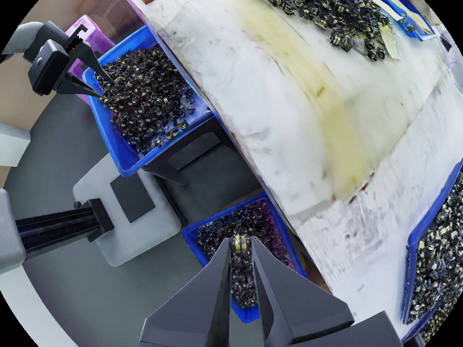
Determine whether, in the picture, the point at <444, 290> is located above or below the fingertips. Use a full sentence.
In the picture, the point at <444, 290> is below the fingertips.

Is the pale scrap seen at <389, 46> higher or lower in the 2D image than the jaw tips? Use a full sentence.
In the 2D image, the pale scrap seen at <389, 46> appears higher than the jaw tips.

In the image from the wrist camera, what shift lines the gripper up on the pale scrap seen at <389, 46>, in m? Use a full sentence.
Aligning the claw with the pale scrap seen at <389, 46> in the gripper's frame takes 0.241m to the right and 0.213m up.

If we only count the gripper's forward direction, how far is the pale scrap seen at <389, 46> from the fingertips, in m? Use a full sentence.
Only counting the approach direction, the pale scrap seen at <389, 46> is forward of the fingertip plane by 0.121m.

